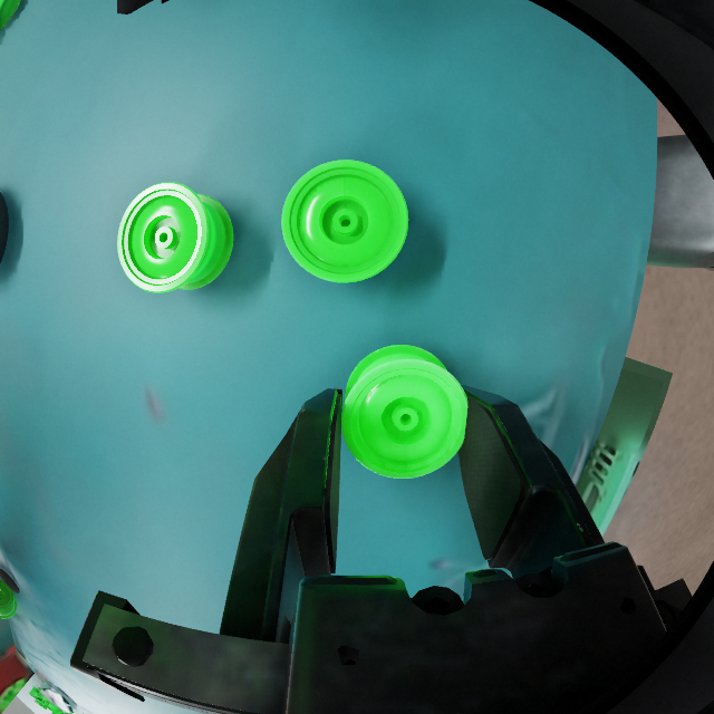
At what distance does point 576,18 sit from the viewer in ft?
0.028

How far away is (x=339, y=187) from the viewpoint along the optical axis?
3.59 inches

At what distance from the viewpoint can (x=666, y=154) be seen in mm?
152

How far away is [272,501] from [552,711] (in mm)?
57

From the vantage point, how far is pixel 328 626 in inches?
0.96

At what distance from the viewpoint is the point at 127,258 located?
0.096 m

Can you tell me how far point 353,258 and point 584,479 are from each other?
0.697 meters

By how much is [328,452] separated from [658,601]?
62mm

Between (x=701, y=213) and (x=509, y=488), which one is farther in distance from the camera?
(x=701, y=213)

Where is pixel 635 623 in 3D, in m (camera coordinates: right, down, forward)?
(0.025, 0.024, 0.020)

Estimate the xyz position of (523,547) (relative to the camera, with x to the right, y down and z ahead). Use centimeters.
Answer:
(3.5, 3.9, 6.3)

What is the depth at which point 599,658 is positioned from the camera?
0.72 inches

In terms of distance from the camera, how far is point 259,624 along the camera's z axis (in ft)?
0.139

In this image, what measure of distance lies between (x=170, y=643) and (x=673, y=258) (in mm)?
295

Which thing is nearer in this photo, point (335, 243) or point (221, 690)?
point (221, 690)

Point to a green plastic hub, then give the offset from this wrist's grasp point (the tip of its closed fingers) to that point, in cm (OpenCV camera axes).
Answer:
(157, 249), offset (-7.5, -4.5, -1.1)

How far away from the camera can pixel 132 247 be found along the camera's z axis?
0.097m

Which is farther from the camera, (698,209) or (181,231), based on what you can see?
(698,209)
